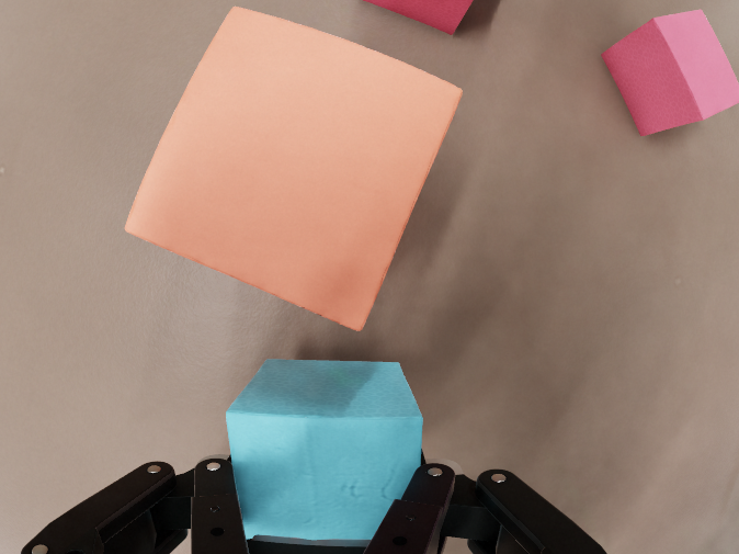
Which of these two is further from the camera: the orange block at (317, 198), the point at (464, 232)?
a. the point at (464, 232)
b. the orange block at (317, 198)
a
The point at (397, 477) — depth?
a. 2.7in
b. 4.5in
b
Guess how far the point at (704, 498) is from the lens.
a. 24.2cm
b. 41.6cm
a
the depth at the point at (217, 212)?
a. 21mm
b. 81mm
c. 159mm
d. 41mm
b
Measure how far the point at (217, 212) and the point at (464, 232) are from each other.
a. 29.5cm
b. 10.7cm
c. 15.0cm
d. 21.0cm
c
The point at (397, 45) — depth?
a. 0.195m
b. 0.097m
a
